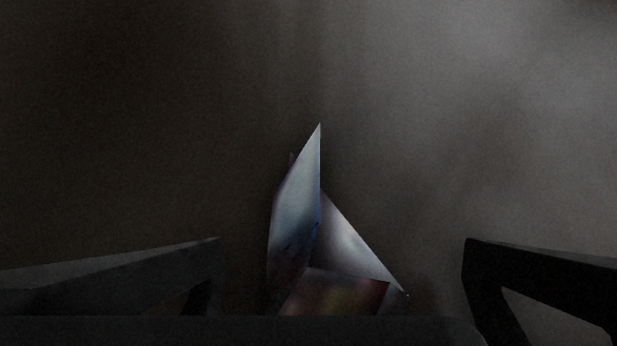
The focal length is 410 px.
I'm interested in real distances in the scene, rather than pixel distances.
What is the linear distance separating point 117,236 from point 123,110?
5.4 cm

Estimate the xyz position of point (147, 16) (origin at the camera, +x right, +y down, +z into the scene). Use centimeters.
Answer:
(-7.5, -7.4, 19.6)

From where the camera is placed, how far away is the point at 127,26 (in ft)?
0.634

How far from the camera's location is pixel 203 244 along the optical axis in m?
0.104

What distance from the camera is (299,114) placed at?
0.170m

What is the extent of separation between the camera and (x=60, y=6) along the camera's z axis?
0.656 ft

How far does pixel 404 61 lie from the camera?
180 millimetres

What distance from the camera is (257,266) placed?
0.144m

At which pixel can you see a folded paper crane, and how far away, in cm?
(305, 228), 13.1 cm

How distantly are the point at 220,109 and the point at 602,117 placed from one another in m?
0.159

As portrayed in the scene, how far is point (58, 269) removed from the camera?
6.3 centimetres

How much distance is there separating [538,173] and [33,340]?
0.164 meters

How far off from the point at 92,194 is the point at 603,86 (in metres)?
0.214

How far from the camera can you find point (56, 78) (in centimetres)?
18.2

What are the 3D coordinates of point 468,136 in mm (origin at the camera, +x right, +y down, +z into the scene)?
(65, -15, 163)

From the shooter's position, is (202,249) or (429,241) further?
(429,241)

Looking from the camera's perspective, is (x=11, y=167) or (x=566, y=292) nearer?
(x=566, y=292)

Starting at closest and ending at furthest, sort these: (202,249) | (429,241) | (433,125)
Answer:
(202,249), (429,241), (433,125)
